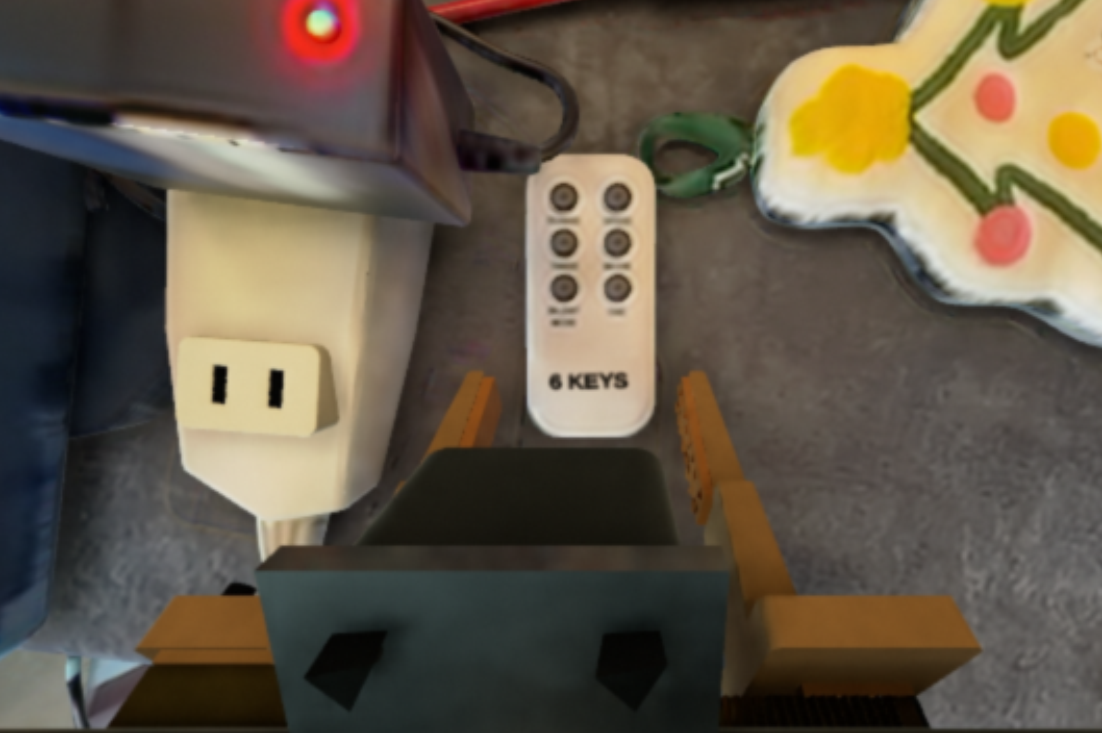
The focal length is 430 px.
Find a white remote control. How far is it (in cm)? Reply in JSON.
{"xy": [600, 340], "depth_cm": 12.5}
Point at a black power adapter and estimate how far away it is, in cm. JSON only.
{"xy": [55, 5], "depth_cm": 5.3}
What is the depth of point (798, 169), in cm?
11.7
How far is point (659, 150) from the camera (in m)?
0.13
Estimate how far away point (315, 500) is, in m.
0.11
